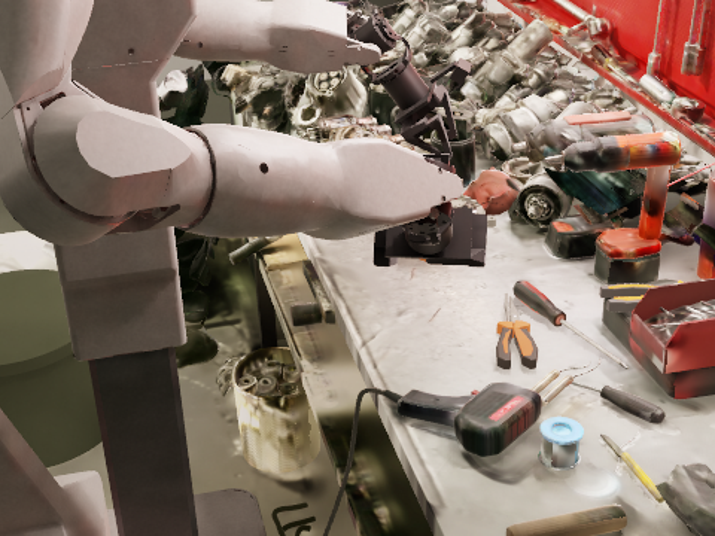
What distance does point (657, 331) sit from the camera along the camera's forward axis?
4.611 ft

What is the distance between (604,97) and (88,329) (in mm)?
1096

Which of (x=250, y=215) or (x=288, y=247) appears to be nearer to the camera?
(x=250, y=215)

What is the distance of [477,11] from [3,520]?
145.0 centimetres

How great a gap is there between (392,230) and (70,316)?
1.514 ft

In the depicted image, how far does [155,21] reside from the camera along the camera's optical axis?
131.3 cm

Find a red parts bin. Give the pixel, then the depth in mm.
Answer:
(697,346), 1365 mm

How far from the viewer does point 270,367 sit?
2.53m

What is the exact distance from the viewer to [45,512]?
65.51 inches

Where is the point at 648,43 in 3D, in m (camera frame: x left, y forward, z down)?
(-0.540, 2.084, -0.416)

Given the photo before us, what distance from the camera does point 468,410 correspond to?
1.33 meters

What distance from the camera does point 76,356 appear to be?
4.957ft

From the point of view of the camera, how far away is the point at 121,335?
151.1 cm

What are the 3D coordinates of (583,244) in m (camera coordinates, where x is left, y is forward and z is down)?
(-0.346, 1.722, -0.035)

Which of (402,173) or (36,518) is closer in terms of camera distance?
(402,173)

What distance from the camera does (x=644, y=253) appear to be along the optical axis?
1.63 metres

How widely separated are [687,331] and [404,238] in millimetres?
357

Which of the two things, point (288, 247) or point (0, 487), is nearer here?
point (0, 487)
